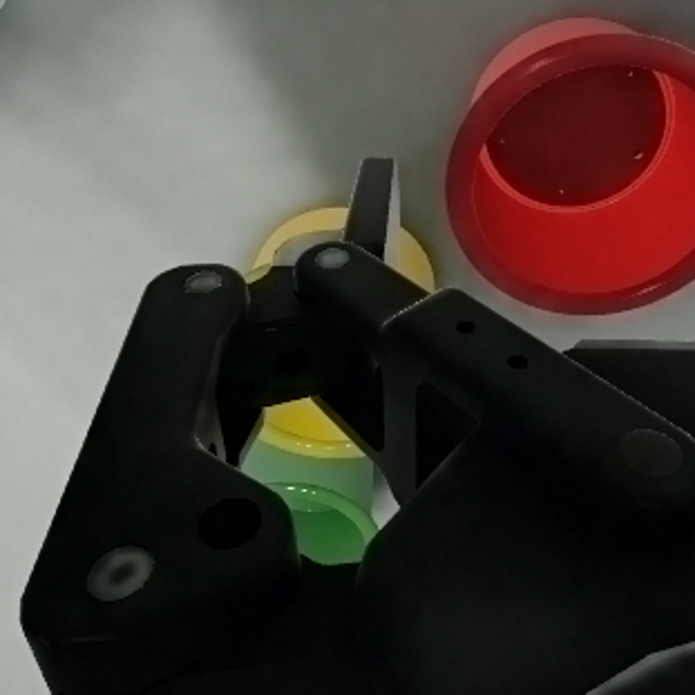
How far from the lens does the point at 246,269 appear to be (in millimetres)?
233

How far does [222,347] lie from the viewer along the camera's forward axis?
0.106 m

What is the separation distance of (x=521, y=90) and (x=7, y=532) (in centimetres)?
26.2

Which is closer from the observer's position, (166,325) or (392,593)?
(392,593)

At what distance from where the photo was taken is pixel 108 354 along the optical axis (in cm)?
25.9

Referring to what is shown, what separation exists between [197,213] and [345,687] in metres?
0.166

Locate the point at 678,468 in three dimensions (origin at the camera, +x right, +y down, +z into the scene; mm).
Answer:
(31, 11, 71)

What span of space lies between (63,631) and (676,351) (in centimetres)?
7.3

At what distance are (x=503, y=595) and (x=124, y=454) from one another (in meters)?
0.042

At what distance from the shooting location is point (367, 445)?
4.59 inches

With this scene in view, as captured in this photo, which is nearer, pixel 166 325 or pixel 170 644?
pixel 170 644

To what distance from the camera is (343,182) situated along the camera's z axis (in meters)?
0.212

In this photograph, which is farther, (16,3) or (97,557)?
(16,3)

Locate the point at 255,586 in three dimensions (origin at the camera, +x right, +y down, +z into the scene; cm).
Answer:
(-0.8, 2.1, 7.6)

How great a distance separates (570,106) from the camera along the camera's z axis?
0.603 feet

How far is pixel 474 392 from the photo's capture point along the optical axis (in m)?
0.085

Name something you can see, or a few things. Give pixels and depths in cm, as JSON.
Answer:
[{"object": "red container", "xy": [564, 141], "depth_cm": 19.0}]

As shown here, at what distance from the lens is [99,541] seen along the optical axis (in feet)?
0.256
